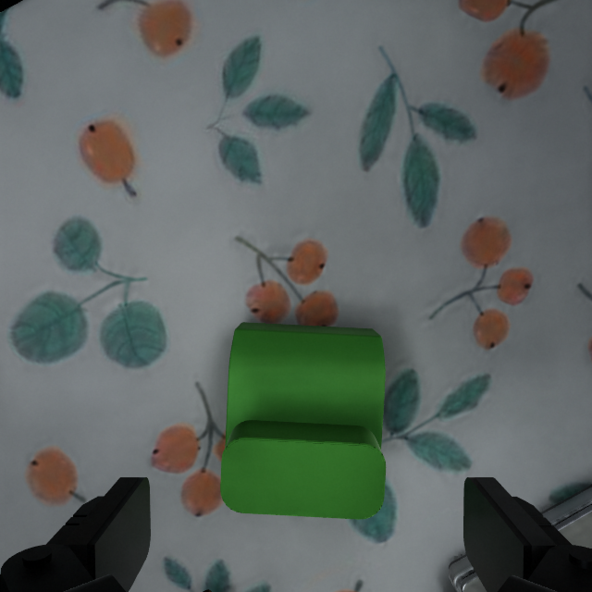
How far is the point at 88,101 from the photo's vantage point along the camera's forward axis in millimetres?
235

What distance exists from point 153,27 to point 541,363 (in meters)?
0.23

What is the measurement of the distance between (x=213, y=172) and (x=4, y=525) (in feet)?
0.64

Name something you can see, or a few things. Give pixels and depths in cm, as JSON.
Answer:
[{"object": "green toy block", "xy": [292, 440], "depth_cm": 18.3}]

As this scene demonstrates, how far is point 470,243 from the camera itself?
23.7cm

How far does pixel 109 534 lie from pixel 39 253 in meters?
0.17

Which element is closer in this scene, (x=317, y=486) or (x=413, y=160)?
(x=317, y=486)

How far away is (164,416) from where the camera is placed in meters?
0.24

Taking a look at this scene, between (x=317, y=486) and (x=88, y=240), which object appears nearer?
(x=317, y=486)

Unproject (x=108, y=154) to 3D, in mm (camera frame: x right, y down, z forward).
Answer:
(-86, -65, 236)

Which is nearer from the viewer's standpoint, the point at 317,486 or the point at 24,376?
the point at 317,486

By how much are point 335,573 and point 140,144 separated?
0.22m

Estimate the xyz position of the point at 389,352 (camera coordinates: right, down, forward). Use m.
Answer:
(0.044, 0.026, 0.241)

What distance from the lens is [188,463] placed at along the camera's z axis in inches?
9.62

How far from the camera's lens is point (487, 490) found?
128mm

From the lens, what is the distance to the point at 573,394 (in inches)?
9.47

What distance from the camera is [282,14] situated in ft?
0.76

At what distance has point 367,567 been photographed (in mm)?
246
